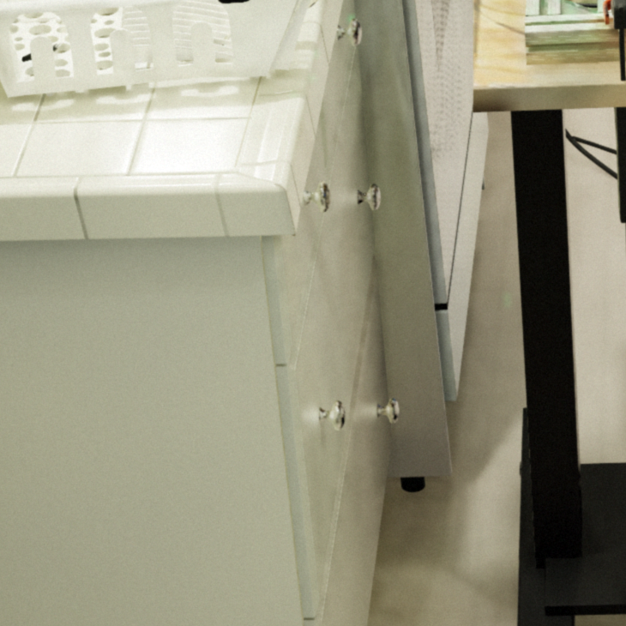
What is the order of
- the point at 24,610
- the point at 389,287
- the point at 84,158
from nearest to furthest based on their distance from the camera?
1. the point at 84,158
2. the point at 24,610
3. the point at 389,287

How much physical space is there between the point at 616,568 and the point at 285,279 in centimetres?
86.8

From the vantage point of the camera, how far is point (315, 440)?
303.4 centimetres

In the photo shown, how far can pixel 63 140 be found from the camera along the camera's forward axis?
2.863 meters

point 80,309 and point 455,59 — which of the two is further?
point 455,59

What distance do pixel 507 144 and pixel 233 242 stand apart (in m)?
1.940

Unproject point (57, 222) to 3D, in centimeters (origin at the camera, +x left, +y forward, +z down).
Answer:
(24.2, 278.7, -8.5)

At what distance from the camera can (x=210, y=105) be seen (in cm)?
290.2

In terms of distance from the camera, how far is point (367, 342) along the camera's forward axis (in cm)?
354.1

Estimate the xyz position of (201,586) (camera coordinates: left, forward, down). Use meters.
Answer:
(0.114, 3.028, 0.280)

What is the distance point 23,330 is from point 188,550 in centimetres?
30.0

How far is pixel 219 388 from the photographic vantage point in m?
2.895

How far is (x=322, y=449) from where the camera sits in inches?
121.85

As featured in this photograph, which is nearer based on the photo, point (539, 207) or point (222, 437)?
point (222, 437)

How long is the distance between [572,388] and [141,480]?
676mm

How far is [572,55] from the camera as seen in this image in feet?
9.809

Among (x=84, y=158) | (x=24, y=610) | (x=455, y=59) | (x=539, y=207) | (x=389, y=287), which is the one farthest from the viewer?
(x=455, y=59)

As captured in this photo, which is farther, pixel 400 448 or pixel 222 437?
pixel 400 448

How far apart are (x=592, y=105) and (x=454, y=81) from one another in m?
0.974

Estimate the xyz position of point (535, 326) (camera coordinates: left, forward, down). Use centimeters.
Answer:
(-25.6, 340.0, 1.5)

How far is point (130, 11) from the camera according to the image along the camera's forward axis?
3.016 meters

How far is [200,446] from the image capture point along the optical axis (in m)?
2.935

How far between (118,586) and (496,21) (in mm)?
708
